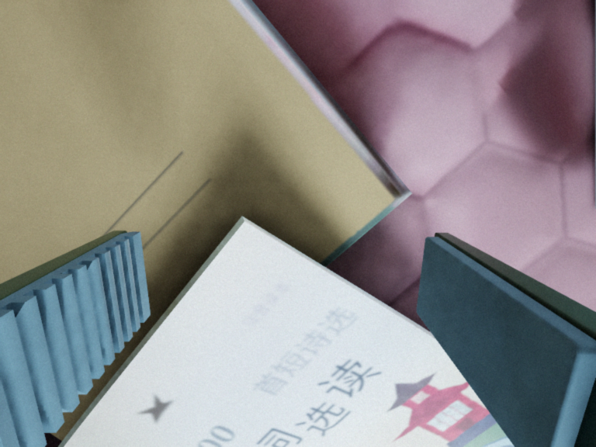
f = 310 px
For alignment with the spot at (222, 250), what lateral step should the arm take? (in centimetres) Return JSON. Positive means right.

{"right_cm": -1.9}

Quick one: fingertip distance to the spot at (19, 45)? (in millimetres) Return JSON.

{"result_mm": 115}

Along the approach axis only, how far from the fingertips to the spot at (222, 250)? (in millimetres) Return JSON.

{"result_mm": 14}

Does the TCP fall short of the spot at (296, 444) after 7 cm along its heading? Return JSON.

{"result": false}

